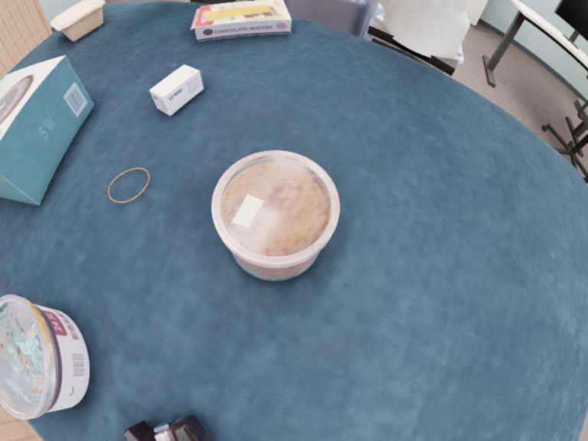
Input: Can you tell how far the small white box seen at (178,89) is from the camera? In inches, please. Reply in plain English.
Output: Maybe 10.5 inches.
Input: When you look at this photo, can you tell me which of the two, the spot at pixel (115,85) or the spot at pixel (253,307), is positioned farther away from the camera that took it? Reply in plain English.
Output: Looks like the spot at pixel (115,85).
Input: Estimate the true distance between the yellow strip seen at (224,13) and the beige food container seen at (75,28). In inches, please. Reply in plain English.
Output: The distance is about 15.0 inches.
